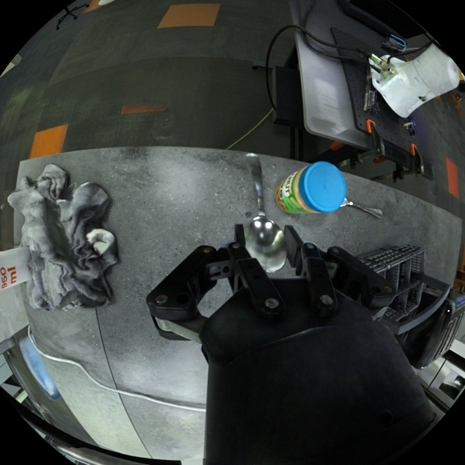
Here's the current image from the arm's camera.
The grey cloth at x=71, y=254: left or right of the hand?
Left.
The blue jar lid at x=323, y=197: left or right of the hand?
Right.
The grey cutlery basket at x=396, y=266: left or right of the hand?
Right.
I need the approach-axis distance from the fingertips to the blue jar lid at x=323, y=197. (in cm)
8.3 centimeters.
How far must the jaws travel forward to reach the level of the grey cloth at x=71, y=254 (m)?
0.068 meters.
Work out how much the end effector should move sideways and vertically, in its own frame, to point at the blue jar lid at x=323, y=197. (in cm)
9.7 centimeters to the right and 1.5 centimeters up.
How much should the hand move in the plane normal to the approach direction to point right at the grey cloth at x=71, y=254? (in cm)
32.2 centimeters to the left and 7.4 centimeters down.
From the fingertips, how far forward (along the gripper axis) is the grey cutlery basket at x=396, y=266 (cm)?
7.8 centimeters.
